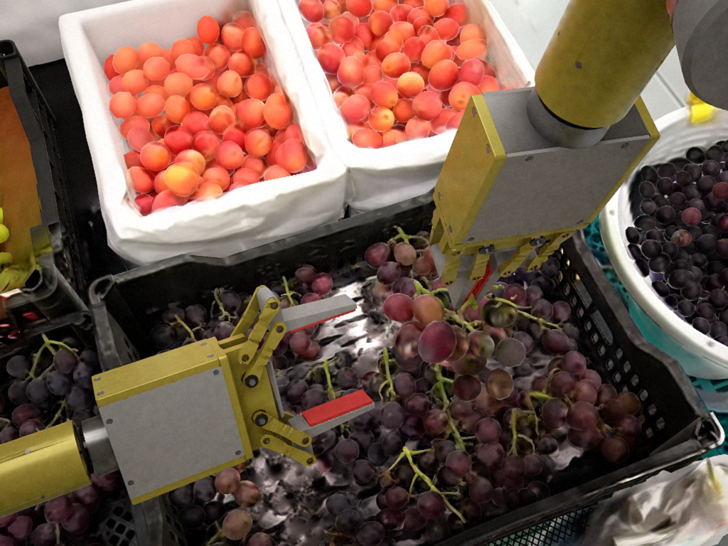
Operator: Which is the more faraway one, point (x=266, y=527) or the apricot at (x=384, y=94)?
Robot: The apricot at (x=384, y=94).
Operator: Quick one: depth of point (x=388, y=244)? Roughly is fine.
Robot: 88 cm.
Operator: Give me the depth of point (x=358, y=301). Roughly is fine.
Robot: 88 cm.
